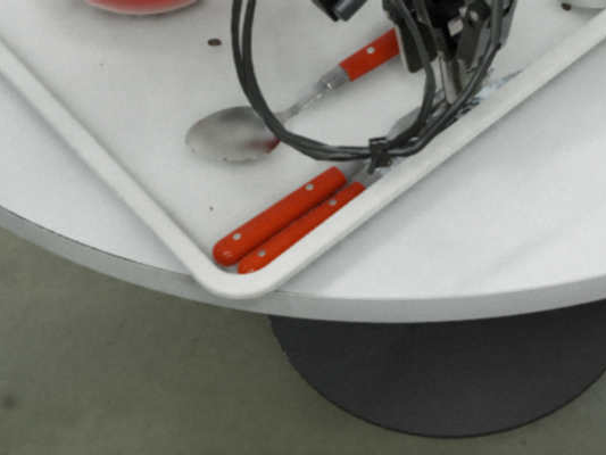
Measured from the camera, the spoon at (232, 127) is 955 mm away.
Looking through the camera, pixel (233, 159) is about 929 mm away.
Of the two, pixel (68, 286) and pixel (239, 230), the one nearest the camera is pixel (239, 230).
Of pixel (265, 372) and pixel (160, 66), the one farther from the camera is pixel (265, 372).
